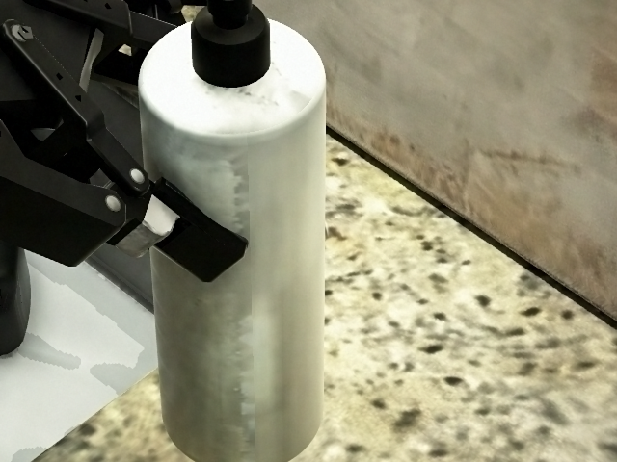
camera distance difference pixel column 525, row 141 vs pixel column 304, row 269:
18.2 cm.
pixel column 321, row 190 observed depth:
75.5 cm.
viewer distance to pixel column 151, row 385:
93.3 cm.
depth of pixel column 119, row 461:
90.6 cm.
